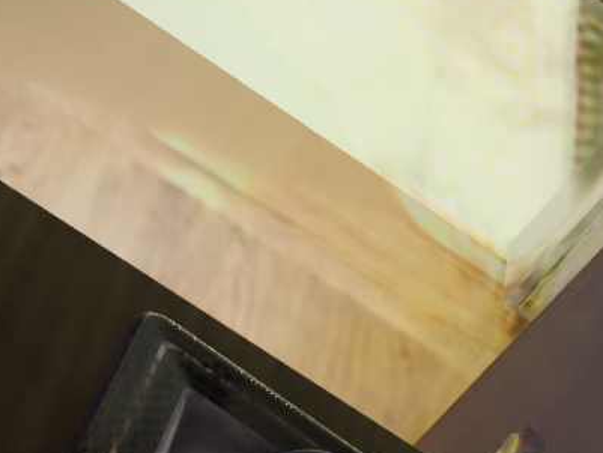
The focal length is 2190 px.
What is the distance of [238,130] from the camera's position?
88.36 inches

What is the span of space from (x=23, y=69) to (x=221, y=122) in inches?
9.56

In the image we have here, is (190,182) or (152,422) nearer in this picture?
(152,422)

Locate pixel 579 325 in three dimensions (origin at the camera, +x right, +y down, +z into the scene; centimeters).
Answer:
(11.2, 4.0, 88.5)

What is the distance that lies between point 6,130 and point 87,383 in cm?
148.4

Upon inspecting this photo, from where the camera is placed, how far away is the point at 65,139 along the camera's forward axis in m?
2.042

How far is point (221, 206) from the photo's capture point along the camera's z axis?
6.960 ft

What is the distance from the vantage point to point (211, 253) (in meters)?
2.053

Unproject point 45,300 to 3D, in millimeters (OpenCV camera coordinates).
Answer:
(-64, 18, 546)

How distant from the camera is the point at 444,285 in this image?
7.452 ft

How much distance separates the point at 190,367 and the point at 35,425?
39mm

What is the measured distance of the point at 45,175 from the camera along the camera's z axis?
1.981m

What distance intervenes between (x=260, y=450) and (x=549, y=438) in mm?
344

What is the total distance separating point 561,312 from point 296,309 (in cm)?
116.6

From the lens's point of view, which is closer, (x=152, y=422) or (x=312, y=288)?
(x=152, y=422)

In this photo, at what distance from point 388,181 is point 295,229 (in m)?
0.216

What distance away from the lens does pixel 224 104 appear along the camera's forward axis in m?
2.265

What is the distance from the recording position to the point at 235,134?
7.330 feet

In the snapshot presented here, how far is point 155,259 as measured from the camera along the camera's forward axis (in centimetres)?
199.1

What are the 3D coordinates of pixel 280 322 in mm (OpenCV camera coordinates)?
(-20, 90, 2040)
